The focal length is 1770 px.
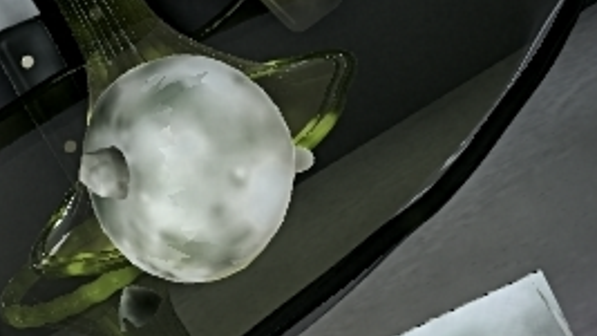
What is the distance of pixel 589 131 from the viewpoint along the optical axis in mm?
678

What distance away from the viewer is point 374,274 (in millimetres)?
665

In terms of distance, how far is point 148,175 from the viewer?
404mm

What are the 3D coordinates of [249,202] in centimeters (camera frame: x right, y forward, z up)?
(-1.1, 40.6, -0.8)

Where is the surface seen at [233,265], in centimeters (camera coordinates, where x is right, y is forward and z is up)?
(-1.5, 41.5, -2.3)

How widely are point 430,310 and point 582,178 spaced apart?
7.9 centimetres

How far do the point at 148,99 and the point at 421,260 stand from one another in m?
0.264

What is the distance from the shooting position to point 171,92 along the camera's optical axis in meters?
0.408

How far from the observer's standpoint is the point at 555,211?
0.632 m

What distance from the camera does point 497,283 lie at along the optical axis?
60.7cm

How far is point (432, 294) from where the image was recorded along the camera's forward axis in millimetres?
625

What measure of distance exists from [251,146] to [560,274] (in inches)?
8.29

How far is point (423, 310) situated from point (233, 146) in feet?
0.746

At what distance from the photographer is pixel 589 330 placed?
548 mm

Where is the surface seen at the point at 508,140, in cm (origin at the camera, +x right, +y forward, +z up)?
(8.4, 71.1, 1.1)

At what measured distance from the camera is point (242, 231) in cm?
40.7
